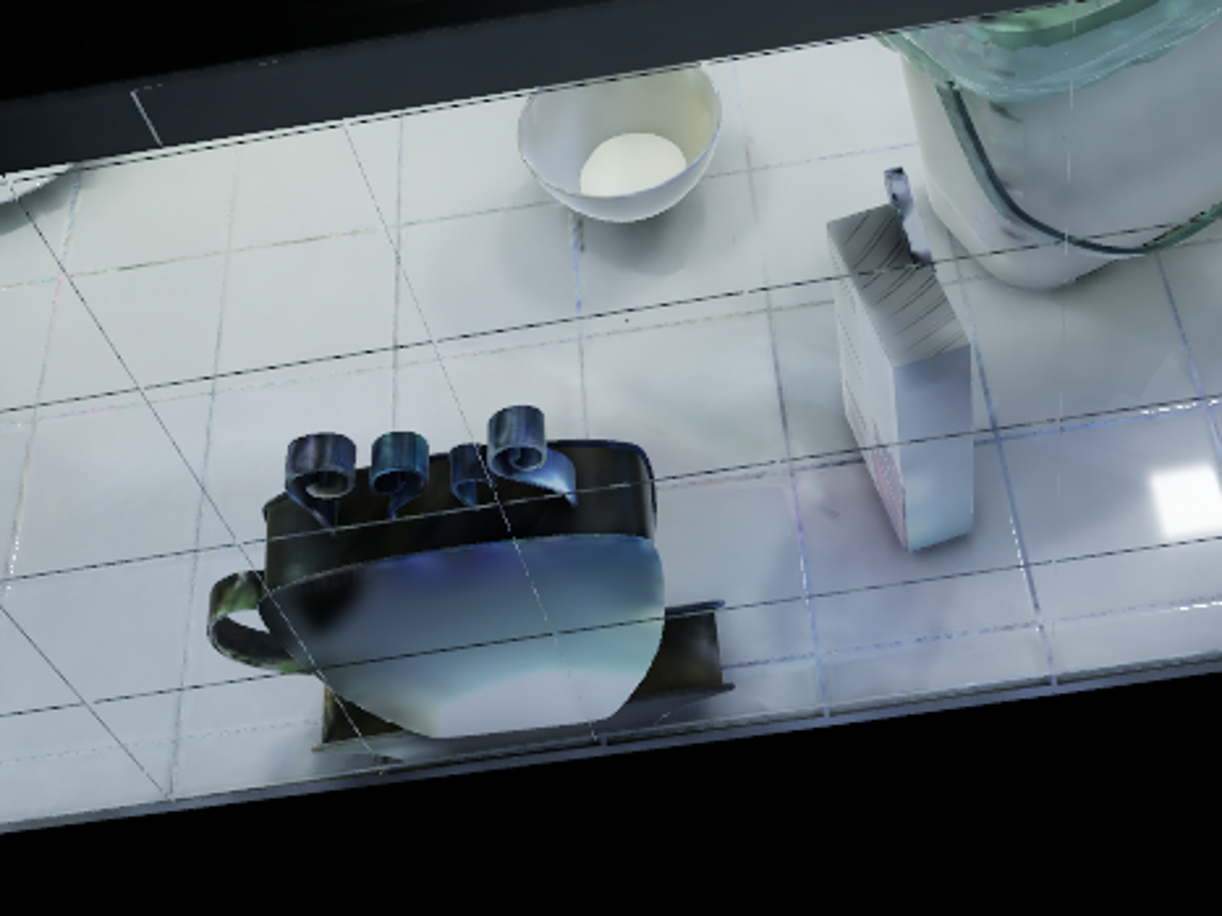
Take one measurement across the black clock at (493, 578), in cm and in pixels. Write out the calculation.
True size ~ 21.1 cm
Opposite edges: (206, 618), (659, 556)
Size in the image = sqrt((659 - 206)**2 + (618 - 556)**2) = 457 px
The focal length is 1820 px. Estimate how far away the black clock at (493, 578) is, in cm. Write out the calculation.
Distance = focal length * true size / size in the image = 1820 * 21.1 / 457 = 84.0 cm
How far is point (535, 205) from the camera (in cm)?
113.9
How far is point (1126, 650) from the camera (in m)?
0.89
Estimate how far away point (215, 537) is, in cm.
101.9
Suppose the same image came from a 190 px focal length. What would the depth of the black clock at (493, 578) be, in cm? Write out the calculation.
Distance = focal length * true size / size in the image = 190 * 21.1 / 457 = 8.8 cm
